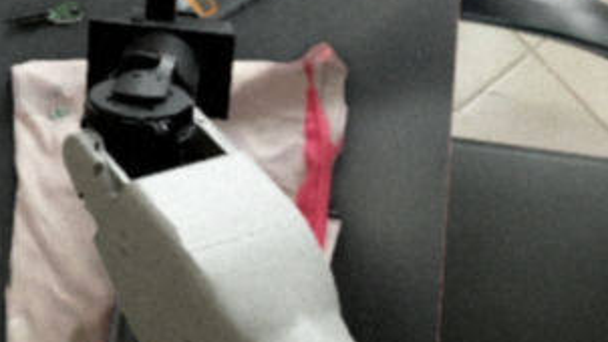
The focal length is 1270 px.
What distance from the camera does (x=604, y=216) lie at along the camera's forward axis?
1.34 metres

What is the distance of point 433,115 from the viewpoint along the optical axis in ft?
3.37

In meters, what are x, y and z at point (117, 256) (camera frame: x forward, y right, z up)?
(0.744, -0.109, -0.050)

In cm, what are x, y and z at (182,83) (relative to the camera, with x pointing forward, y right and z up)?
(82.7, -7.9, 5.7)

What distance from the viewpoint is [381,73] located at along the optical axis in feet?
3.40

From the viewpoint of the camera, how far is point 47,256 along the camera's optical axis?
0.96 metres

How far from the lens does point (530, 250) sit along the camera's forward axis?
1.32m

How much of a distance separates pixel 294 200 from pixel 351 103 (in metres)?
0.10

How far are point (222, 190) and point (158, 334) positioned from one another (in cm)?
9.1

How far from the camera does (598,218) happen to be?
52.70 inches

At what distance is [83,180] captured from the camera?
2.472ft

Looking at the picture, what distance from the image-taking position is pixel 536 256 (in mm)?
1320

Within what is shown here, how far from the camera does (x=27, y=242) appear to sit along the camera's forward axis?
963mm

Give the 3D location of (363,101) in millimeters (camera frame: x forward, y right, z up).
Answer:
(1027, 48, 56)

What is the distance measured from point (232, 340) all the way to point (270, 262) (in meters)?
0.05
